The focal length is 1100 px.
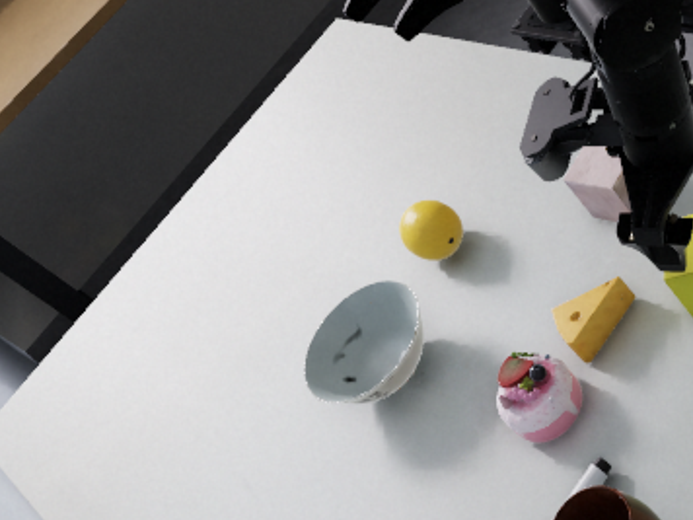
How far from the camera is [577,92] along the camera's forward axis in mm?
784

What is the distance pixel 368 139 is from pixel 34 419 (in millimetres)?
508

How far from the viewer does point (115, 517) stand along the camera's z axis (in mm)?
1209

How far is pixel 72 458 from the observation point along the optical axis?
4.330 ft

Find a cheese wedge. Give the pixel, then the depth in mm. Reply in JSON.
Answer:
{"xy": [579, 330], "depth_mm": 906}

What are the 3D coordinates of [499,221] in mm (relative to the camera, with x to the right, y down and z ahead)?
(153, -39, 1101)

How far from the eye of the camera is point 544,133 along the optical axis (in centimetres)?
78.2

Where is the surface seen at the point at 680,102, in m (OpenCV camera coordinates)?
(0.227, -0.107, 0.722)

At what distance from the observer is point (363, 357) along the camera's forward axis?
1089 millimetres

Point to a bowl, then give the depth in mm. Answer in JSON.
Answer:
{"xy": [380, 314], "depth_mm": 1087}

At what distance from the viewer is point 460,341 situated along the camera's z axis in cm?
103.8

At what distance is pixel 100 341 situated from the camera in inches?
56.47

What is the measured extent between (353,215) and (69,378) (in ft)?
1.35

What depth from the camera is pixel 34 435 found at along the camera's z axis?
1398 millimetres

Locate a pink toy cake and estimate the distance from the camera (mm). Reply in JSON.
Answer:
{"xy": [542, 398], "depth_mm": 886}
